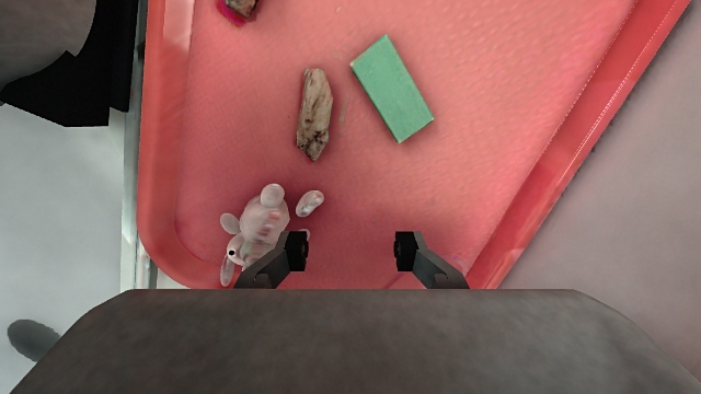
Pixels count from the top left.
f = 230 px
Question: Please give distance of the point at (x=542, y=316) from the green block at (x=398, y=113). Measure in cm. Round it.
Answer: Straight line: 13 cm.

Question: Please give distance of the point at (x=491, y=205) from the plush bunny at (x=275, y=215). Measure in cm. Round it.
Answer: Straight line: 17 cm.

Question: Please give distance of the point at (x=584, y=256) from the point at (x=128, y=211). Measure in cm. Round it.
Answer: Straight line: 35 cm.

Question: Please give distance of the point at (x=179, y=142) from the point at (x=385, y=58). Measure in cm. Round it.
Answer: Straight line: 17 cm.

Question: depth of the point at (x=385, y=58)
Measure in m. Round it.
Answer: I'd estimate 0.15 m.

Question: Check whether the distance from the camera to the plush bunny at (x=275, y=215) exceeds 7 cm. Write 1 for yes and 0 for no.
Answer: 1

